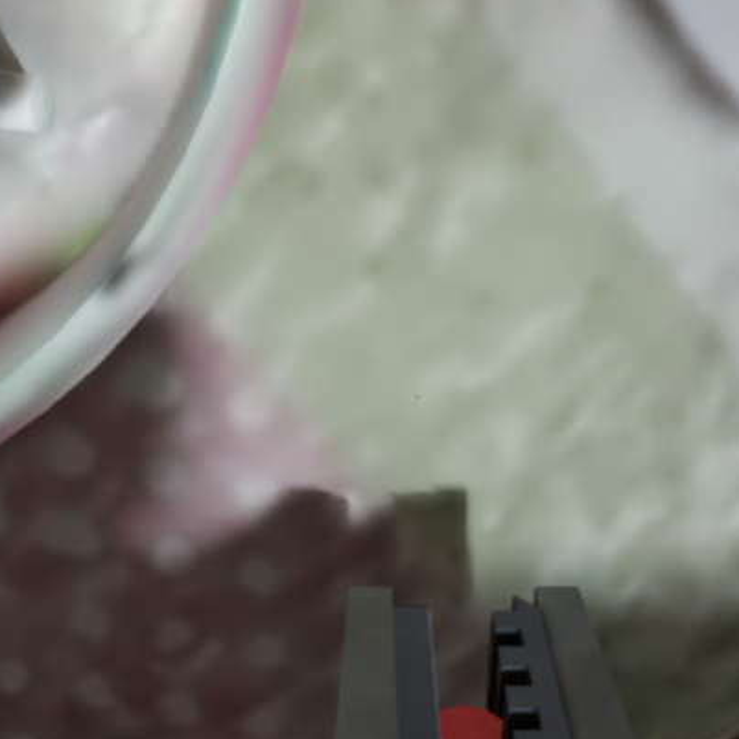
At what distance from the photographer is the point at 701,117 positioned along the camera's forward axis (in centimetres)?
9.0

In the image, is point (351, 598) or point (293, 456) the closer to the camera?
point (351, 598)

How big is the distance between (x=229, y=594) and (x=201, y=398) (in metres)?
0.023

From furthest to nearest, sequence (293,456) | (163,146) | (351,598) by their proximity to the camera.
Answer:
(293,456), (351,598), (163,146)

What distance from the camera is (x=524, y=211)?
9.3 cm

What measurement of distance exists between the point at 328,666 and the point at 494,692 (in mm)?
36

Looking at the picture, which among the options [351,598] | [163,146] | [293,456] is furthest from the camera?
[293,456]

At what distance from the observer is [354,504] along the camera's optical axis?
105 mm

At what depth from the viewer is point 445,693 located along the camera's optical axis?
11.4 centimetres

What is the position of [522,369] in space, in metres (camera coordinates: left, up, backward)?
(-0.016, 0.000, -0.099)

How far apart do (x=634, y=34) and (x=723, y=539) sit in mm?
54

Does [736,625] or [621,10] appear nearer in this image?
[621,10]

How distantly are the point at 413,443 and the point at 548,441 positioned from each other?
14 millimetres

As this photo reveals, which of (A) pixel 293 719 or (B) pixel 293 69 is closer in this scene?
(B) pixel 293 69

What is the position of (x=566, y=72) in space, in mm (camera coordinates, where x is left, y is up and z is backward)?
(-18, 27, -88)

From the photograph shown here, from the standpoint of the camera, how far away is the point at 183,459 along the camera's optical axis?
10.3cm

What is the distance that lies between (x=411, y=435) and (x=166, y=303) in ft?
0.094

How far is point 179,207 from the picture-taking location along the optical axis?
4.7 cm

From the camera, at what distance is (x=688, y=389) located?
0.329 ft

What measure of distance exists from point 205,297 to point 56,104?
39mm

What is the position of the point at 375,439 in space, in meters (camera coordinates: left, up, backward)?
(-0.001, -0.007, -0.102)

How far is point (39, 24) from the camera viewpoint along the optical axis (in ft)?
0.188

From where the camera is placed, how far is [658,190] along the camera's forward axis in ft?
0.303
